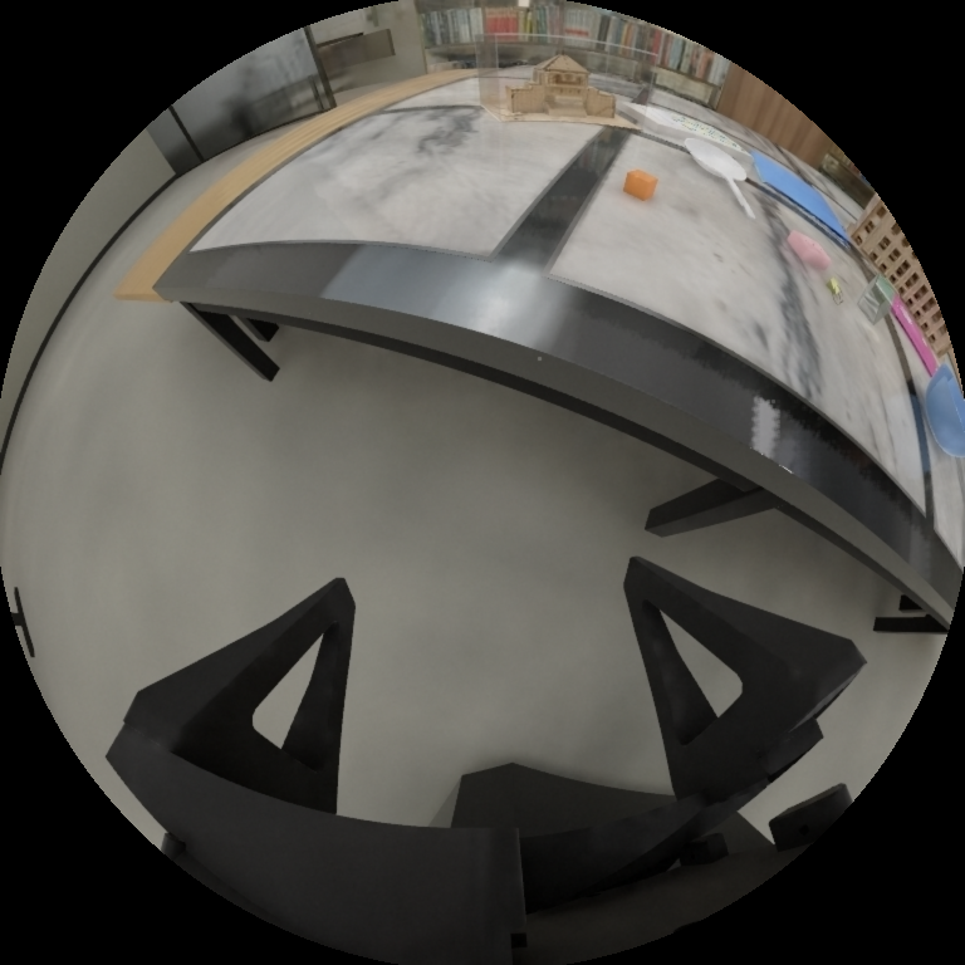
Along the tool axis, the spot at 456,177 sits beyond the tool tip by 32.1 cm.
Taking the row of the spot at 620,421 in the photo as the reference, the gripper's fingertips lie below it.
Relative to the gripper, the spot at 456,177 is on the left.
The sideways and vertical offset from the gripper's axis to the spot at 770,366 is 23.6 cm to the right and 7.3 cm up.
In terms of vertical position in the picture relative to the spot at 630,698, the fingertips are further up.
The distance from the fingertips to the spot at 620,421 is 22.1 cm.
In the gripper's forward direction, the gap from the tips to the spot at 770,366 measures 12.7 cm.
